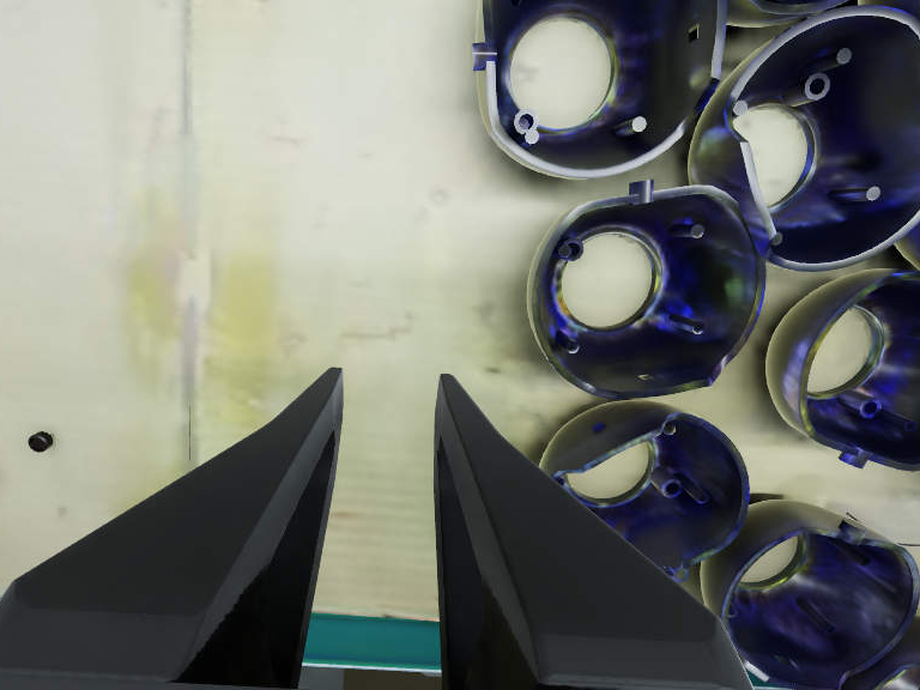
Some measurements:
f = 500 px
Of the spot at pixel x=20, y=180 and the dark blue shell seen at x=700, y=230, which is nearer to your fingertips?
the dark blue shell seen at x=700, y=230

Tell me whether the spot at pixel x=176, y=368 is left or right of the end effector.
left

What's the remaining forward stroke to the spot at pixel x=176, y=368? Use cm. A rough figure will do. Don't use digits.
five centimetres

